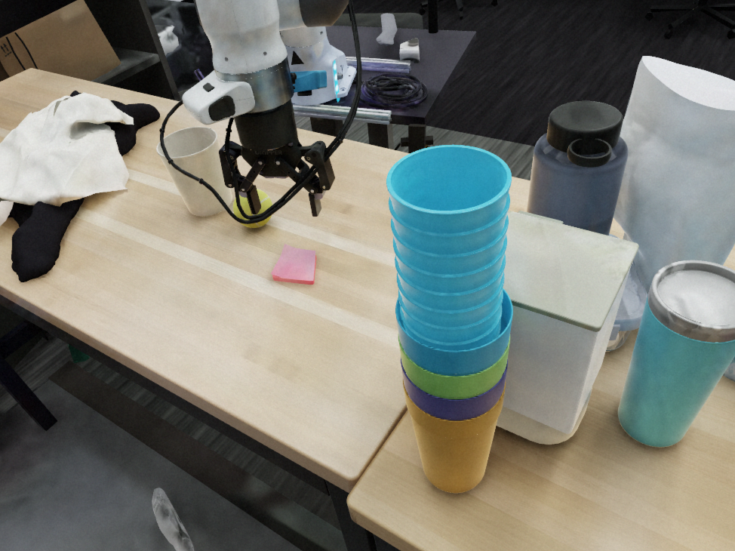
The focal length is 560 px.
Q: Estimate the camera's range to the tall orange cup near column 460, row 462.
A: ~0.504 metres.
Q: Estimate the camera's range to the white cloth near column 66, row 165.
A: ~1.003 metres.
Q: Estimate the camera's range to the black shirt near column 30, row 236.
A: ~0.911 metres.
Q: Estimate the camera's range to the purple cup near column 429, row 403.
A: ~0.446 metres.
Q: Estimate the camera's range to the spot at column 323, row 61.
A: ~1.401 metres.
Q: Estimate the camera's range to the teal tumbler near column 671, row 344.
A: ~0.471 metres.
